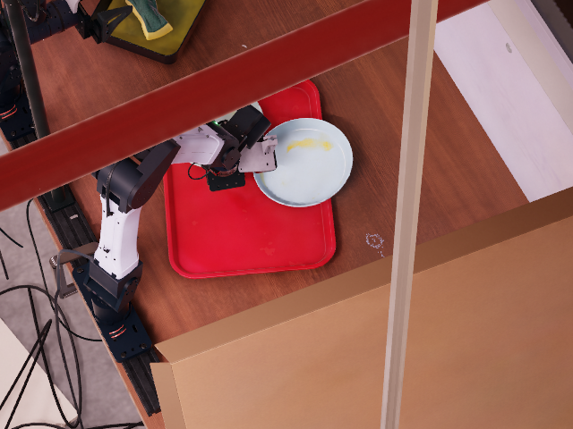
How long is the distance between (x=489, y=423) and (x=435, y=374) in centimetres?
26.4

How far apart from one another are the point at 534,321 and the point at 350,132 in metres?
0.846

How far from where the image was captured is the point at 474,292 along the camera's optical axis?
120.76 inches

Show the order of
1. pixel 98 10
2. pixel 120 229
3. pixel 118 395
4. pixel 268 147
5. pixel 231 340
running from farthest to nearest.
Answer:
1. pixel 118 395
2. pixel 98 10
3. pixel 268 147
4. pixel 120 229
5. pixel 231 340

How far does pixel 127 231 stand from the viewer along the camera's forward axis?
11.590 ft

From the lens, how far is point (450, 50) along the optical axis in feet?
12.996

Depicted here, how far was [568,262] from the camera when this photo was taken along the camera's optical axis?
10.189 ft

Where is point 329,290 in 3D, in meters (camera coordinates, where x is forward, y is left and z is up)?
(2.944, -0.060, -0.105)

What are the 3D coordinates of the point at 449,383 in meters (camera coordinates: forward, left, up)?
(3.282, -0.250, -0.260)

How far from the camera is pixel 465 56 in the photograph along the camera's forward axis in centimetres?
389.9

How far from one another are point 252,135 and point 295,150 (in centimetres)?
23.5

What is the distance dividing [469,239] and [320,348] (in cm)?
26.1

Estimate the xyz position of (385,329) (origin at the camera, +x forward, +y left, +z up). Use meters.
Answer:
(3.052, -0.141, -0.164)

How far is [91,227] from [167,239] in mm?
145

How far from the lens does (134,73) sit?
4033 mm

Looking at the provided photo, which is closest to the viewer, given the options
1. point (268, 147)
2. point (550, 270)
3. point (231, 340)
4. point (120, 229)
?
point (231, 340)

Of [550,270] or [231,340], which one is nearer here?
[231,340]

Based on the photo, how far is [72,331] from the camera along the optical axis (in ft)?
15.081

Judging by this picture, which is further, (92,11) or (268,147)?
(92,11)

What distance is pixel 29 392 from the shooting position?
4515 millimetres

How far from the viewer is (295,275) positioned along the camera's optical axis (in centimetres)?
382.5

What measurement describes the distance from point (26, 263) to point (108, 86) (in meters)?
0.778

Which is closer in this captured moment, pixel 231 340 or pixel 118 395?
pixel 231 340
